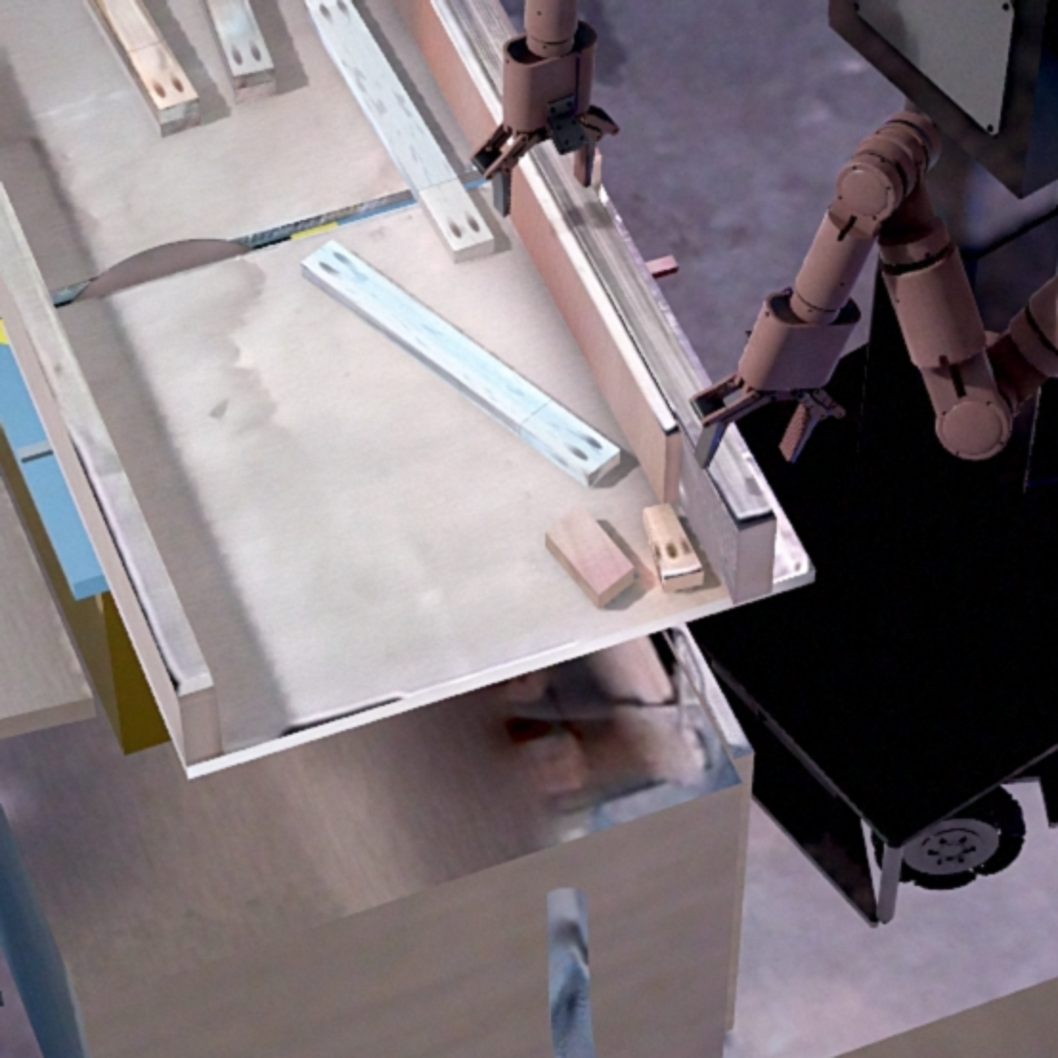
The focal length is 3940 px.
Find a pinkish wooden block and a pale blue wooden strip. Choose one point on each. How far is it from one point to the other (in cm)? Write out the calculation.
Pinkish wooden block: at (580, 561), depth ≈ 360.4 cm
Pale blue wooden strip: at (473, 374), depth ≈ 374.5 cm
Offset across the image ≈ 20.7 cm
Depth offset = 374.5 − 360.4 = 14.1 cm
Straight-line distance = √(offset across the image² + depth offset²) = √(20.7² + 14.1²) = 25.0 cm
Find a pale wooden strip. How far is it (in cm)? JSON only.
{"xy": [419, 171], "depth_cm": 390.9}
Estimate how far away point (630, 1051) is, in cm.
423.4
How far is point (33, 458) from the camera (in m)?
3.728
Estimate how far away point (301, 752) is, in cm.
392.6
